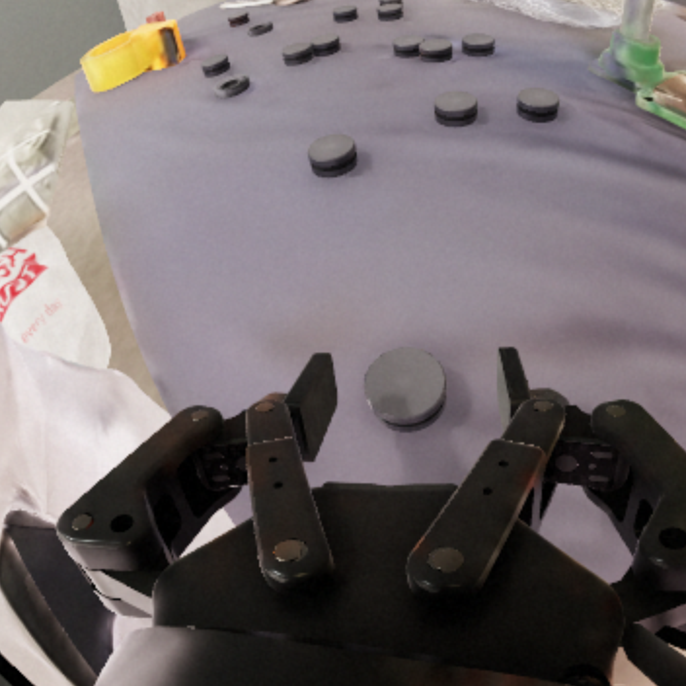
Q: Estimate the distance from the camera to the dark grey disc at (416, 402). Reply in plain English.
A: 18.2 cm from the camera.
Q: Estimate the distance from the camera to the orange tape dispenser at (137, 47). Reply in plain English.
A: 50.9 cm from the camera.
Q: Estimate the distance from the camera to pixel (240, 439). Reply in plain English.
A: 12.5 cm from the camera.
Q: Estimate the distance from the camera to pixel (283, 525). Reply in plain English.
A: 8.1 cm from the camera.
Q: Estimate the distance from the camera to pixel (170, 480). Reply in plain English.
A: 11.0 cm from the camera.
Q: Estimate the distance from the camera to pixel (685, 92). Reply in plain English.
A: 27.4 cm from the camera.
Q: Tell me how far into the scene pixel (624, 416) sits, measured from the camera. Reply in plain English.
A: I'd estimate 9.7 cm.
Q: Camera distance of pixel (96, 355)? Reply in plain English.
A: 74.9 cm, roughly.
